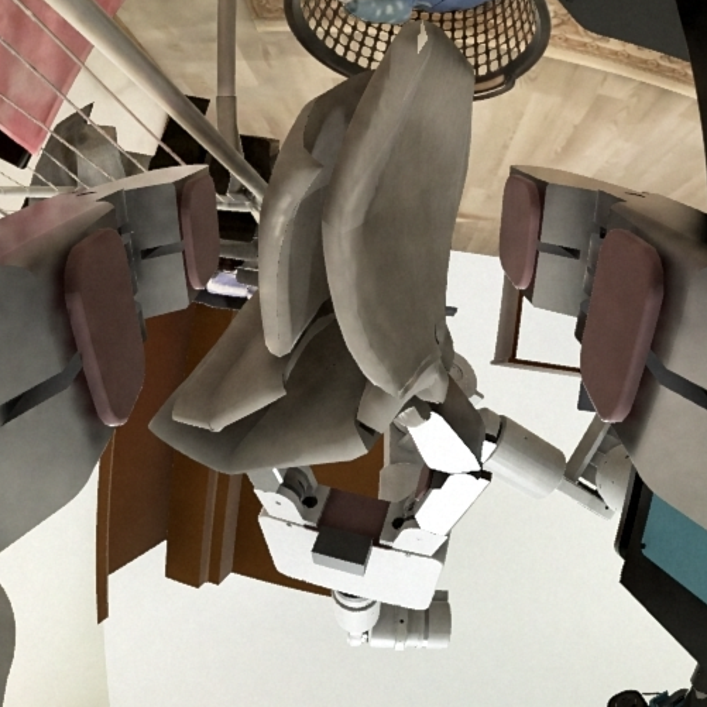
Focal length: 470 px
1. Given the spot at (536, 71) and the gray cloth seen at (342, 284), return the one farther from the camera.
The spot at (536, 71)
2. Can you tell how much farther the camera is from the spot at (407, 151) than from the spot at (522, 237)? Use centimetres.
Roughly 5.3 cm
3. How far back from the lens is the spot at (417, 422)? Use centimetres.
Roughly 23.0 cm
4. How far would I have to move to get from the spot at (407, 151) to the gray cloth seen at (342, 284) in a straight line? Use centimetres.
Roughly 6.3 cm
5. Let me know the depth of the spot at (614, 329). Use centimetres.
Roughly 6.6 cm
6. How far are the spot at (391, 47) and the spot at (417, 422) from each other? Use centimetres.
Roughly 16.9 cm
